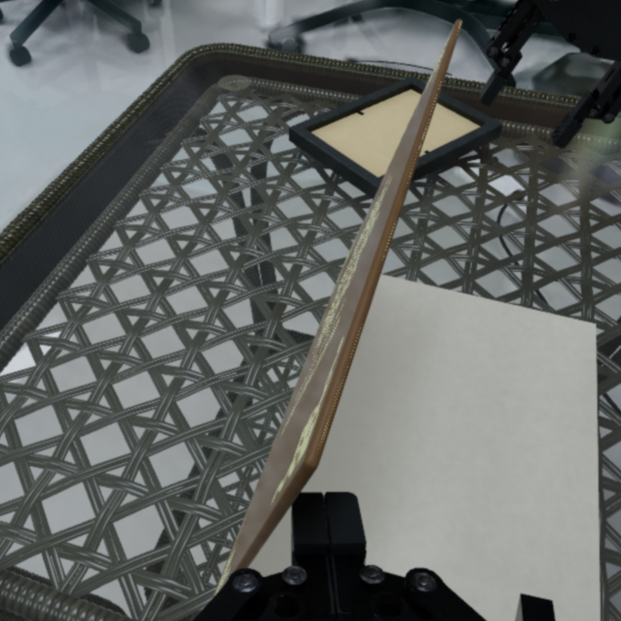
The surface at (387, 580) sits 0.121 m from the camera.
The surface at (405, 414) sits 0.293 m from the camera.
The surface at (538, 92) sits 0.611 m from the camera.
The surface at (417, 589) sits 0.116 m from the camera.
